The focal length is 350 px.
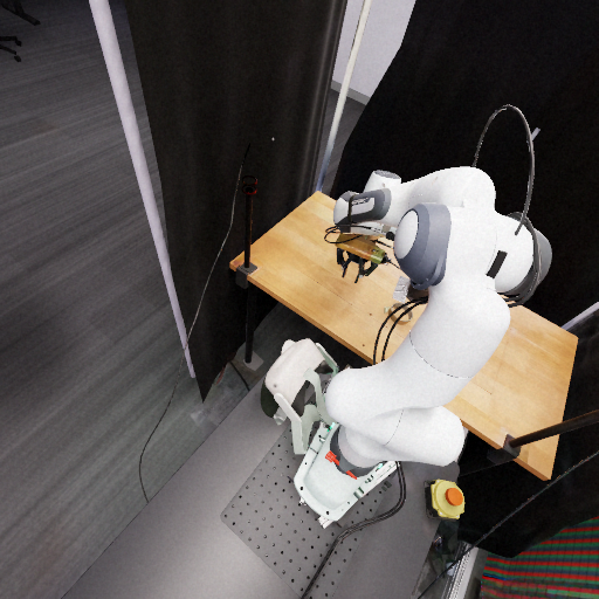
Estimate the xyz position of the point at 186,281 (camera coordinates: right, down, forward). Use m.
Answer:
(-0.344, -0.055, 1.057)

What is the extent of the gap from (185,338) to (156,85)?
3.593ft

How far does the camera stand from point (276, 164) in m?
1.227

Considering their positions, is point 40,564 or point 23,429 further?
point 23,429

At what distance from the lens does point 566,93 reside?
1141mm

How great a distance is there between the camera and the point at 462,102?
1.254 metres

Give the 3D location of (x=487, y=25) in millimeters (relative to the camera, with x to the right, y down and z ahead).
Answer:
(590, -862, 1090)

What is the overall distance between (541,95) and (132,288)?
2.163m

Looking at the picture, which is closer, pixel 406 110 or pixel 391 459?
pixel 391 459

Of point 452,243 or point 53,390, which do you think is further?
point 53,390

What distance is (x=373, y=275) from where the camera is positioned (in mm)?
1340

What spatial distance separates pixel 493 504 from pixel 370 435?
118.4cm

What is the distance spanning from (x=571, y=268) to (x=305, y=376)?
4.163 ft

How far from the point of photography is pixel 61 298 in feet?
6.677

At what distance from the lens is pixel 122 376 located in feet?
6.008

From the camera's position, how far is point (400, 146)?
4.961ft

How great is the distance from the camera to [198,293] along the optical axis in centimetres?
118.9
